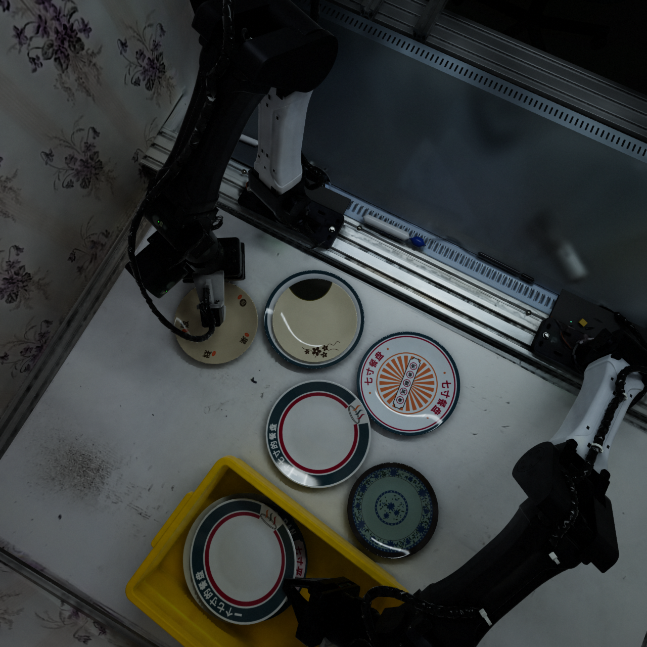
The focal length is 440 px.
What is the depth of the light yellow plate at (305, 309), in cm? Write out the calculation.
Actual size: about 15.4 cm
Edge pixels: (272, 320), (357, 320)
Apparent size = 357 - 272 = 85 px
Distance from the camera = focal length * actual size / apparent size = 440 * 15.4 / 85 = 79.7 cm
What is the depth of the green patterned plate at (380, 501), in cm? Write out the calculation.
Actual size: about 15.4 cm
Edge pixels: (359, 477), (426, 544)
Apparent size = sqrt((426 - 359)^2 + (544 - 477)^2) = 95 px
Distance from the camera = focal length * actual size / apparent size = 440 * 15.4 / 95 = 71.3 cm
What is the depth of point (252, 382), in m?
0.796
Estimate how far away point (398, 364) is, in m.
0.794
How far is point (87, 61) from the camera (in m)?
0.668
